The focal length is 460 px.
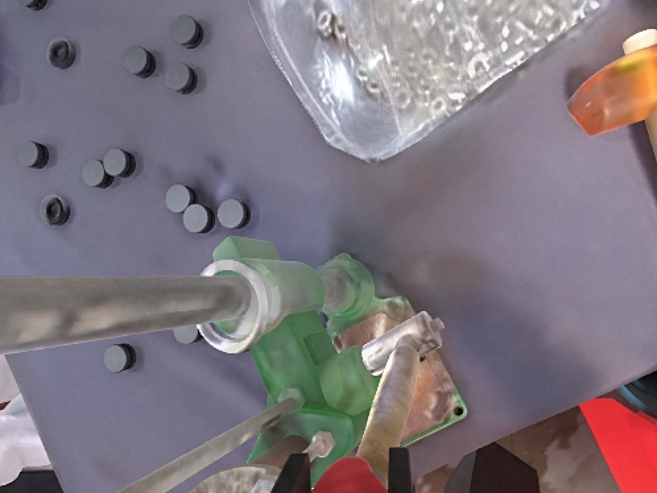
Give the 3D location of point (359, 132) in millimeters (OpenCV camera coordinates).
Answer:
(37, -121, 506)

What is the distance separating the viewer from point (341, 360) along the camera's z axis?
12.29 inches

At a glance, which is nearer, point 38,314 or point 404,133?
point 38,314

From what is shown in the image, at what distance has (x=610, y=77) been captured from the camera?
0.375m

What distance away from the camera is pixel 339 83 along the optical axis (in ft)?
1.673

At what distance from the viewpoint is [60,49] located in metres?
0.676

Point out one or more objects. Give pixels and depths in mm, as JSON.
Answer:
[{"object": "green apparatus", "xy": [343, 398], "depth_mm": 304}, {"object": "orange mallet", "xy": [643, 74], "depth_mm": 362}]

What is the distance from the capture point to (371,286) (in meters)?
0.486

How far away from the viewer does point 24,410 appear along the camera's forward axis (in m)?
0.740

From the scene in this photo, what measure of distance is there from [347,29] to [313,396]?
14.90 inches

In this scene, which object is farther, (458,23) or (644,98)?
(458,23)

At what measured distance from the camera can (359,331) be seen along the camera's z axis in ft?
1.602

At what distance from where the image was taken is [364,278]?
19.00 inches

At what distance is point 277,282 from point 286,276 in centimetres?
1.8

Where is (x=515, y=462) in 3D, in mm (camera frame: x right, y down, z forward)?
(366, 421, 837)

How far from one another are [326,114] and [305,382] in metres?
0.315

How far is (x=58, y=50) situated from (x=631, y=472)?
3.179 ft
